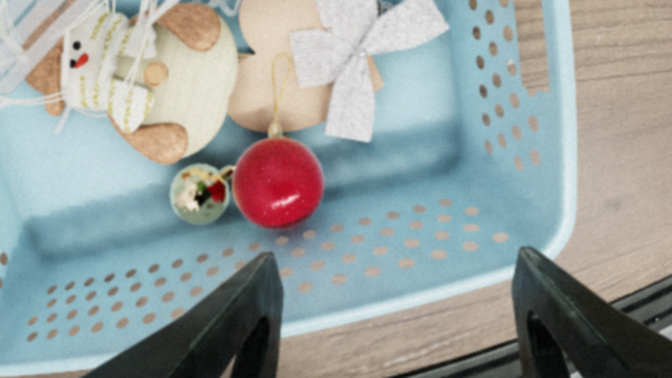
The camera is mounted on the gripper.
1. How far does the hand have to reach forward to get level with the white bow ornament at (416, 27)? I need it in m. A rough figure will do. Leave out the unit.
0.13
2. How far is the red ball ornament at (293, 179) from my fingertips? I need it in m. A rough figure will do. Leave out the unit.
0.10
3. Does the clear rectangular box at (22, 34) lie left or right of the jaws?
left
4. Does reaching the small gold ball ornament at (195, 187) mean moving the hand left or right?
left
5. From the tips of the fingers, how far forward along the approach axis is the clear rectangular box at (22, 34)? I need it in m. A rough figure will do. Leave out the unit.
0.08
6. What lateral correction lines the TCP up with the white bow ornament at (416, 27)? I need it in m. A rough figure will do. Leave out the unit. Use signs: + is left.
-0.01
